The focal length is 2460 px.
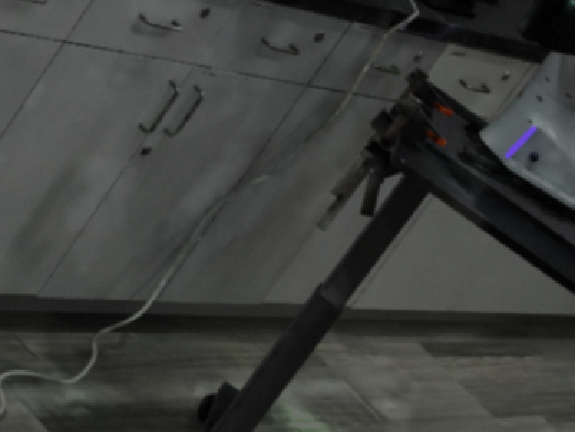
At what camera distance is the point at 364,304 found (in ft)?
18.75

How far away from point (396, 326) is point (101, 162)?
1708mm

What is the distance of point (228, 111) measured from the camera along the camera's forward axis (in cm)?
469.5

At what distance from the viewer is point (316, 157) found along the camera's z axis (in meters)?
5.06

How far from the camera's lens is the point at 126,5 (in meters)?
4.22

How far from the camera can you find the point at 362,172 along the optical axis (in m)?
4.36

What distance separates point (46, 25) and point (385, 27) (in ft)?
3.29

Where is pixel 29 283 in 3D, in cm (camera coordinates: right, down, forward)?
(-48.5, 12.7, 462.0)

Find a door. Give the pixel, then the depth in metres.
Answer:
[212,139], 4.726 metres

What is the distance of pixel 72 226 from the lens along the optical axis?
4.59 metres

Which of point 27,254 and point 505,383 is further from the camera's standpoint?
point 505,383

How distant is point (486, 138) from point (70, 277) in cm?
87.1

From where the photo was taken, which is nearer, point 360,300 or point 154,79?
point 154,79

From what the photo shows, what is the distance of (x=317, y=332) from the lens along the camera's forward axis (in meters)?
4.53

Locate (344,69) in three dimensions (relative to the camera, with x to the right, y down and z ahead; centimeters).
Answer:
(11.4, -29.1, 489.5)

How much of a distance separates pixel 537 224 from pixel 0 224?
957 mm

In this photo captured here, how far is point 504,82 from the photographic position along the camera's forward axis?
5.43m
